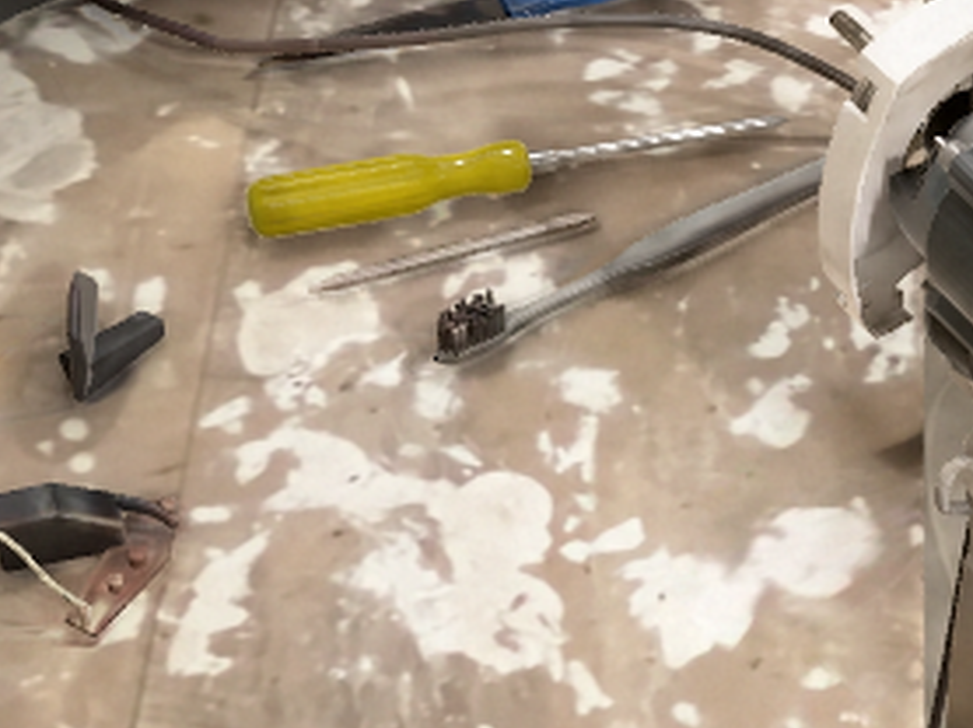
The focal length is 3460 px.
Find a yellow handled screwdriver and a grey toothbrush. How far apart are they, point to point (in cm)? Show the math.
Yellow handled screwdriver: pixel (316, 197), depth ≈ 136.1 cm
Grey toothbrush: pixel (726, 222), depth ≈ 137.4 cm
Difference across the image ≈ 16.1 cm
Depth difference = 137.4 - 136.1 = 1.3 cm
Straight-line distance = √(difference across the image² + depth difference²) = √(16.1² + 1.3²) = 16.2 cm
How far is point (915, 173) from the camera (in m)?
1.209
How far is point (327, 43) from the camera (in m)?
1.389
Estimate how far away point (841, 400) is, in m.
1.324
